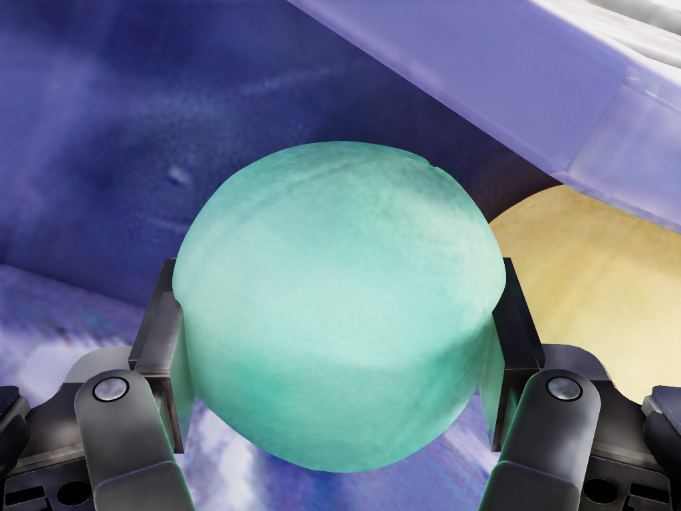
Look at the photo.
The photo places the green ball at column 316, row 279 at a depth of 12.9 cm.
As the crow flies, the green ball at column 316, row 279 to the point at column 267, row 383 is 2.1 cm.
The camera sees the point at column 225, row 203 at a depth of 14.2 cm.
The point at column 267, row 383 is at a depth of 13.5 cm.
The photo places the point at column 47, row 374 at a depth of 17.8 cm.
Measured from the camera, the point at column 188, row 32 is 17.3 cm away.
